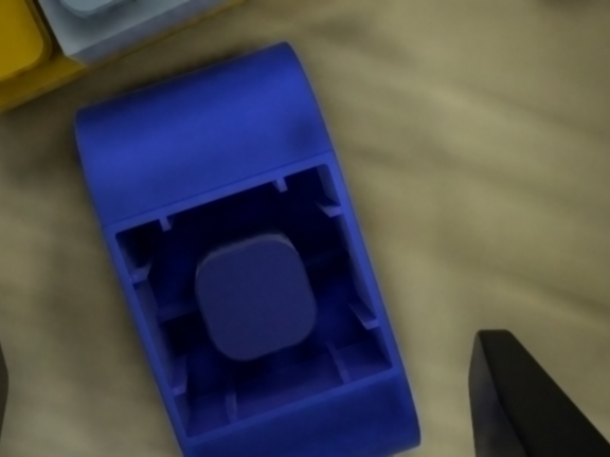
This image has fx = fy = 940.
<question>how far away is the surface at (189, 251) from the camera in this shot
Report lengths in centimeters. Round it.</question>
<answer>14 cm</answer>
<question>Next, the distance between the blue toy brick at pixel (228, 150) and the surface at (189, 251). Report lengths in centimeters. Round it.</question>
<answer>2 cm</answer>
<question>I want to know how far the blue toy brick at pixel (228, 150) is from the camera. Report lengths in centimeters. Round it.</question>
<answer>12 cm</answer>
